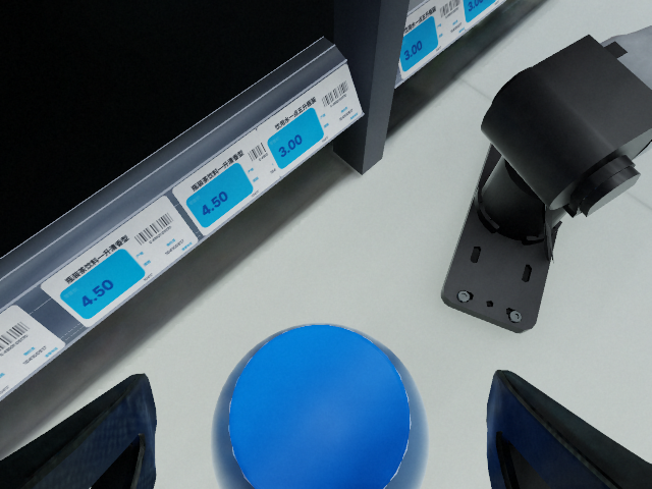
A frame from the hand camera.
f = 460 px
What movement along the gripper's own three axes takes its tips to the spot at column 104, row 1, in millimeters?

left by 161 mm, up by 80 mm, forward by 322 mm

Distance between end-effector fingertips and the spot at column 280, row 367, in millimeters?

13 mm

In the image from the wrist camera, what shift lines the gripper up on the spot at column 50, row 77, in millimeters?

left by 183 mm, up by 33 mm

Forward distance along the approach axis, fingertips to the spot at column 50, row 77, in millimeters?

261 mm

